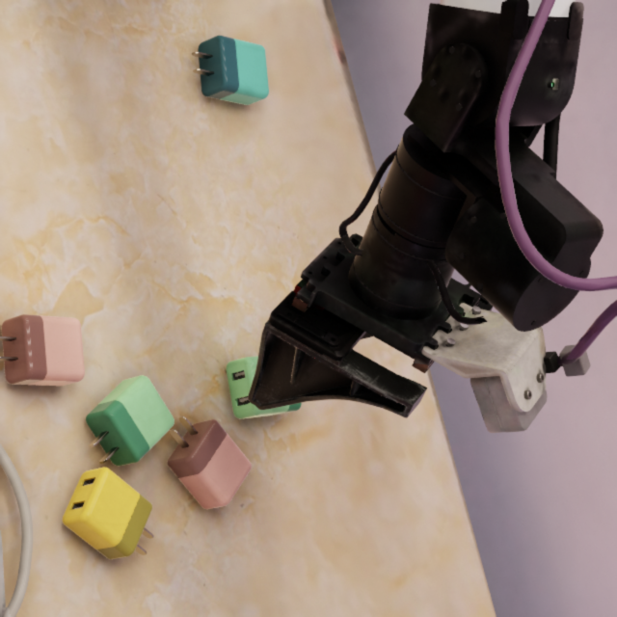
How far is the pink plug at (216, 480) from where the picture was taken, in m?
Answer:
Around 1.27 m
For this image, determine the depth of the teal plug at (245, 63). Use m.
Answer:
Around 1.38 m
Please compute the straight-line distance between the yellow plug at (119, 518) and the green plug at (130, 406). Use m.
Answer:
Around 0.07 m
need distance the teal plug at (245, 63) to the pink plug at (216, 480)
Use m.
Answer:
Around 0.31 m
what is distance of the yellow plug at (119, 518) to the camera
Use m.
Answer:
Around 1.21 m
distance from the surface at (179, 290) to the surface at (249, 459), in m?
Answer:
Around 0.13 m
Depth estimate for the green plug at (130, 406), please. Use m.
Answer:
Around 1.23 m
From the camera, how far is the surface at (64, 63), in m?
Answer:
Around 1.29 m
